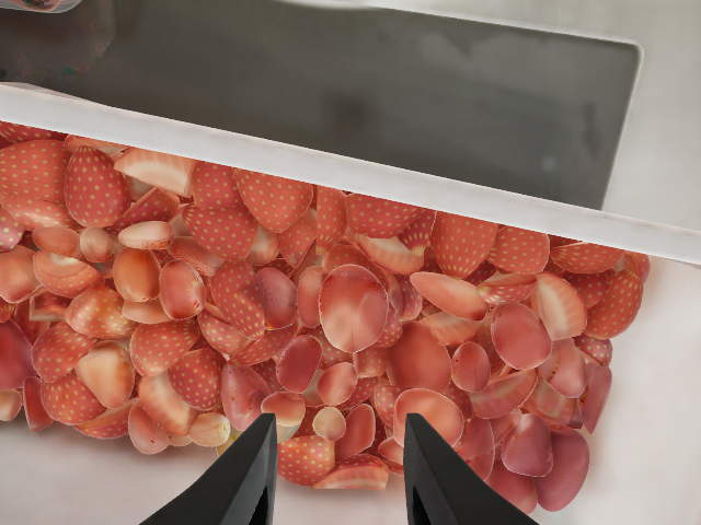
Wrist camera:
[request] Is the gap between the fingertips and pixel 323,378 smaller than 4.6cm? (yes/no)
[reply] No.
[request] gripper to pixel 55,497 move?? left right up down fwd back
Answer in cm.
[reply] Shift 10.9cm to the left, 7.9cm down and 5.5cm forward.
[request] how much further forward from the jaw tips to pixel 171,94
Answer in cm.
[reply] Estimated 16.3cm.
